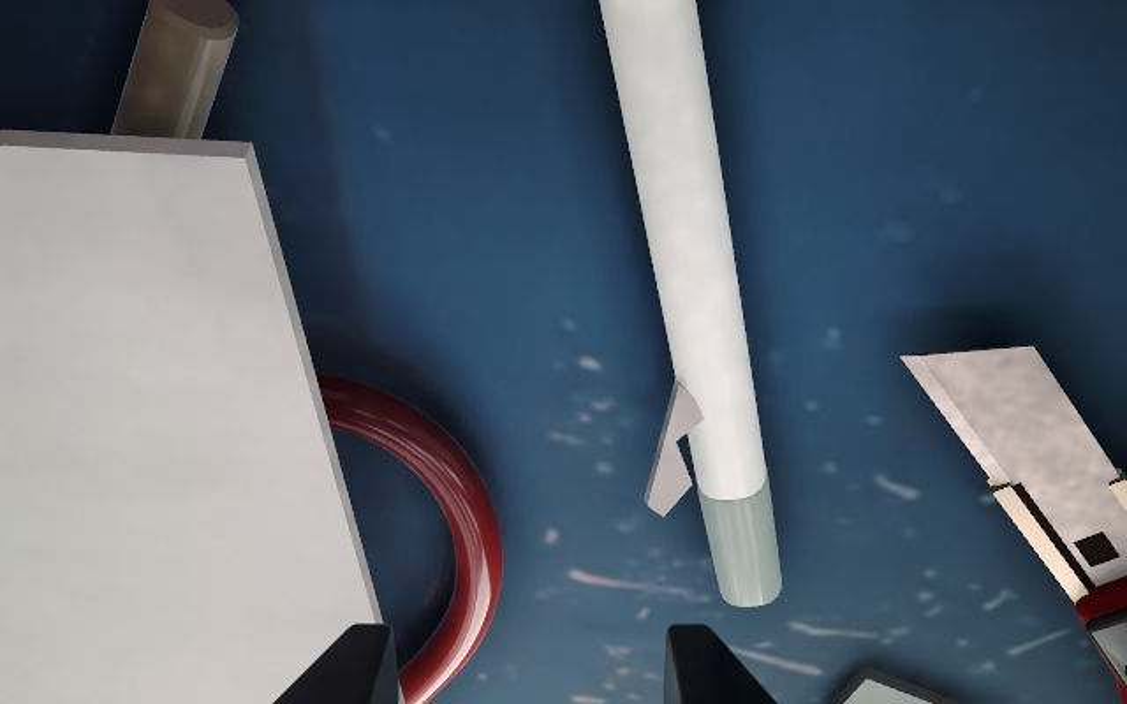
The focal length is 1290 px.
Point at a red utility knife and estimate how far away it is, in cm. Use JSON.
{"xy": [1089, 520], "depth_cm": 20.8}
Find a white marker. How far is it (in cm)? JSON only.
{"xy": [643, 74], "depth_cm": 16.1}
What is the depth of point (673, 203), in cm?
17.2
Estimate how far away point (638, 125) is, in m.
0.166
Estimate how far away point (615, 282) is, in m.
0.196
